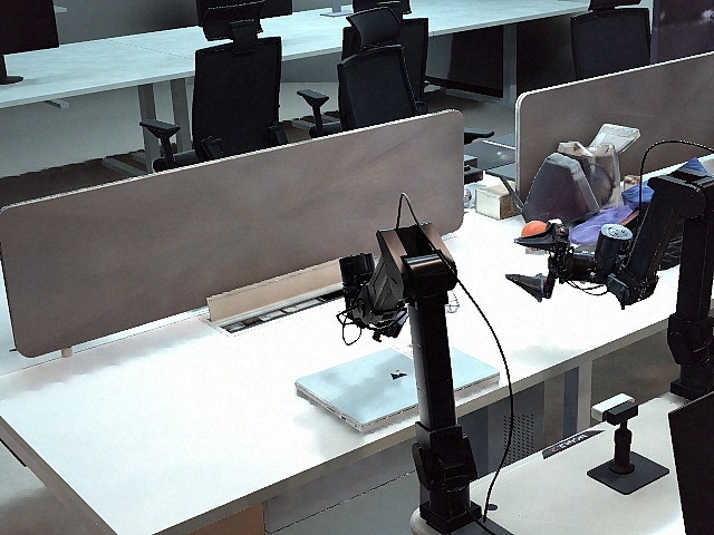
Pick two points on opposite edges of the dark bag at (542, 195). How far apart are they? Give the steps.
Physical size ≈ 19.3 cm
Opposite edges: (518, 206), (586, 178)
Size in pixels = √((586 − 518)² + (206 − 178)²) = 74 px
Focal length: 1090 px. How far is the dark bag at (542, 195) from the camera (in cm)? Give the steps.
Distance = focal length × physical size / size in pixels = 1090 × 19.3 / 74 = 284.3 cm
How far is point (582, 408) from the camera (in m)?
2.793
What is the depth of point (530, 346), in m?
2.205
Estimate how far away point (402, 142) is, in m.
2.644
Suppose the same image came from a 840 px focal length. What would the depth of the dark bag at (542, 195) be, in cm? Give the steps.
Distance = focal length × physical size / size in pixels = 840 × 19.3 / 74 = 219.1 cm
